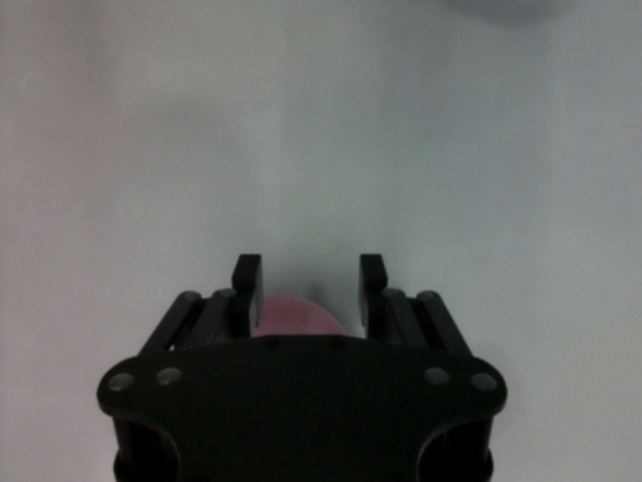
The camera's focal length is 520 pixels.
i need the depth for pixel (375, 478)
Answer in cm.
9.1cm

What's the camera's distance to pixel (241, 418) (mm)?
105mm

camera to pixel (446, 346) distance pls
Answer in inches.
5.2in

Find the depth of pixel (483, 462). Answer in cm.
12.1cm

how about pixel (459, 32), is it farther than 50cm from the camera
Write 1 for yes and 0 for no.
0

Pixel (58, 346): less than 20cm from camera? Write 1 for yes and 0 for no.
0

